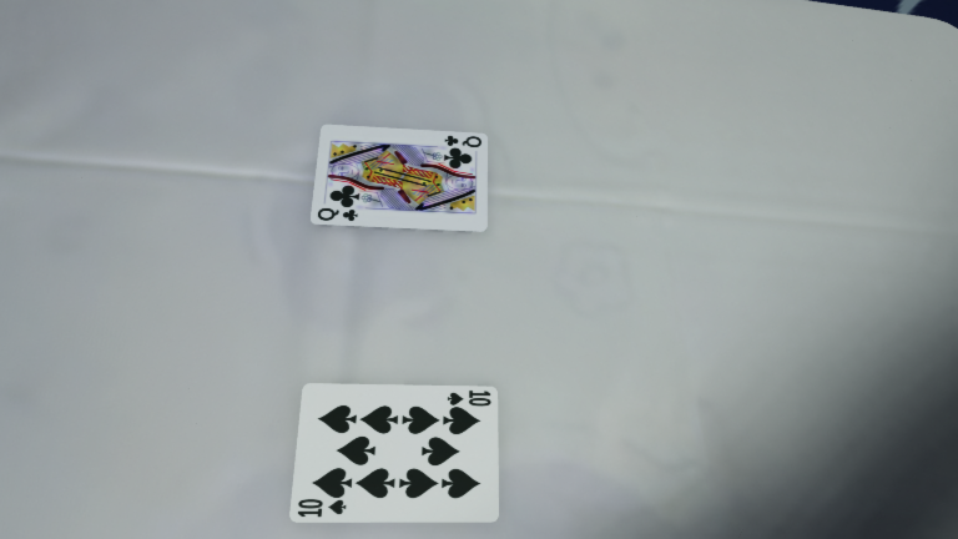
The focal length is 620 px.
Along the camera's viewing axis, the queen playing card at pixel (372,174) is 313 millimeters out.
The longest measurement of the queen playing card at pixel (372,174) is around 86 millimeters.
